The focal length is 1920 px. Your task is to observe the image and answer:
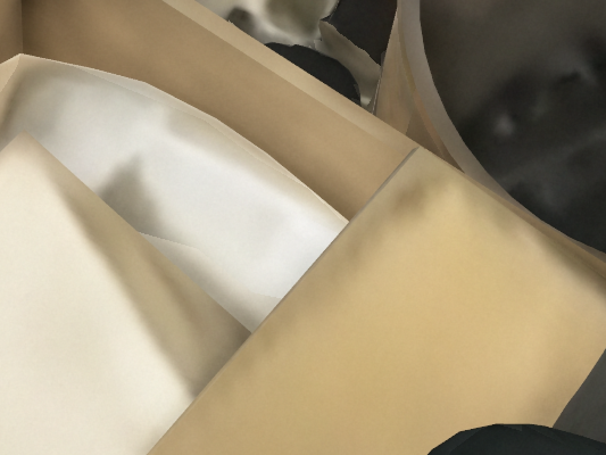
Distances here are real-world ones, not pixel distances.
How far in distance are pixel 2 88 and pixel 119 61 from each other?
0.124 ft

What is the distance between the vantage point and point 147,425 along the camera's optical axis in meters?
0.342

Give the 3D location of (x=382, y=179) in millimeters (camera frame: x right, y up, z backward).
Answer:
(17, 10, -408)

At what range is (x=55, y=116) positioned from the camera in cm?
40.1

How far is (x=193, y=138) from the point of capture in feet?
1.302

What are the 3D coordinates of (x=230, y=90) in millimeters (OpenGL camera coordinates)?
(-16, 30, -418)

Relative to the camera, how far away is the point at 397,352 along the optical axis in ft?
1.146

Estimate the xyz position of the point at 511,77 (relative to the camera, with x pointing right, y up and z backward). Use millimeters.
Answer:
(49, 35, -454)

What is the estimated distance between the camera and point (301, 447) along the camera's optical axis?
339 millimetres

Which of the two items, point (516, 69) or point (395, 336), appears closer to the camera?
point (395, 336)

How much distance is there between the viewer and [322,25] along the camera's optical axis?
0.513 meters

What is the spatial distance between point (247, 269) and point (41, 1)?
0.095 m

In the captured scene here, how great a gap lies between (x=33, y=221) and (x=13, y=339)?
22 millimetres

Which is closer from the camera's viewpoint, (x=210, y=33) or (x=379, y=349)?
(x=379, y=349)

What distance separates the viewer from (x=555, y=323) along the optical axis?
14.37 inches

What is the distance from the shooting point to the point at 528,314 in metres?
0.363

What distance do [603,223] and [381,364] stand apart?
4.43 inches

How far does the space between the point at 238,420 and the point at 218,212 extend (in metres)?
0.064

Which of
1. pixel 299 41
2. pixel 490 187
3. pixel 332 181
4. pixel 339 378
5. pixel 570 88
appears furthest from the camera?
pixel 299 41

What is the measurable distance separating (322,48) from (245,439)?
0.207 meters

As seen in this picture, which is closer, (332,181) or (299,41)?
(332,181)

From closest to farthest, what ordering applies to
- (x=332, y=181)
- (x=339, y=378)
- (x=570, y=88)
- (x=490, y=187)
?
(x=339, y=378) → (x=490, y=187) → (x=332, y=181) → (x=570, y=88)

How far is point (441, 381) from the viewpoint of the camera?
353mm
